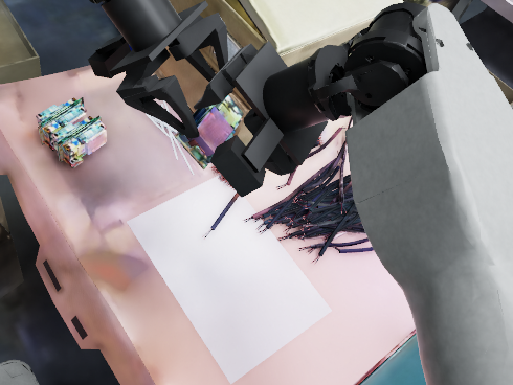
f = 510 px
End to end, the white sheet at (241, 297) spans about 29.3 centimetres.
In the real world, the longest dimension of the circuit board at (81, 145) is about 8.9 centimetres.
